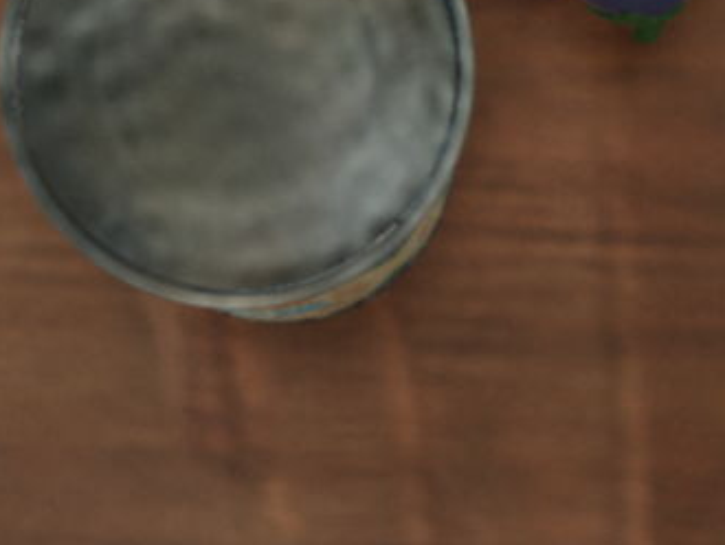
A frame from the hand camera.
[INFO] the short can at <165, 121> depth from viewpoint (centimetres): 14.6
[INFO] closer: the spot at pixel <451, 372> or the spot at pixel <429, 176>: spot at pixel <429, 176>
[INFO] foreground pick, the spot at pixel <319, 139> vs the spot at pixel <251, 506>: spot at pixel <319, 139>
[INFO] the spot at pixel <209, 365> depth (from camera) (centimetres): 19.5
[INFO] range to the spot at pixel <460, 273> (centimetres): 19.5
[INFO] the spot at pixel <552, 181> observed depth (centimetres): 19.5
